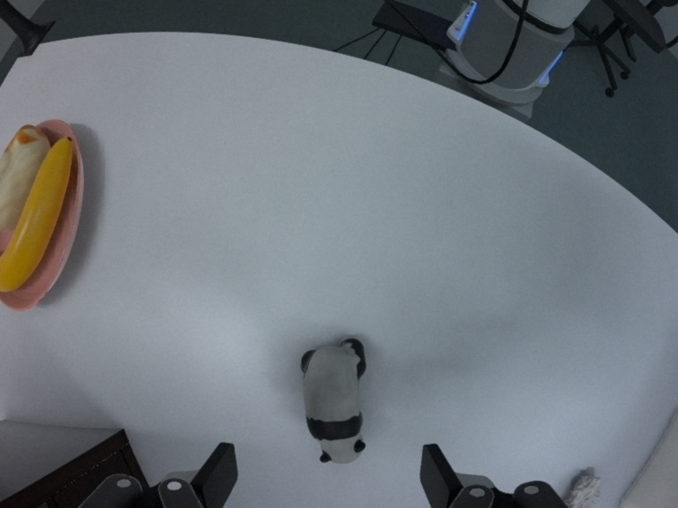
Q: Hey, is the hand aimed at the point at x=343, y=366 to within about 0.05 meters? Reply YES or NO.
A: YES.
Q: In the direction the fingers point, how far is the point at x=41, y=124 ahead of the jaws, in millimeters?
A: About 50 millimeters.
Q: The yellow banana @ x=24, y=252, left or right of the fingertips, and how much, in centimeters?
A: Left: 27.8 centimeters.
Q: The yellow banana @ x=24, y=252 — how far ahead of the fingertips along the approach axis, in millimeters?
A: About 37 millimeters.
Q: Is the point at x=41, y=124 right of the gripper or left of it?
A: Left.
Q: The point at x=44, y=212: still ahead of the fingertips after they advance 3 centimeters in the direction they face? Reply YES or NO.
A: YES.
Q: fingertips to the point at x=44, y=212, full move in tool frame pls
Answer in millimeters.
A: Left: 256 millimeters; up: 136 millimeters; forward: 44 millimeters.
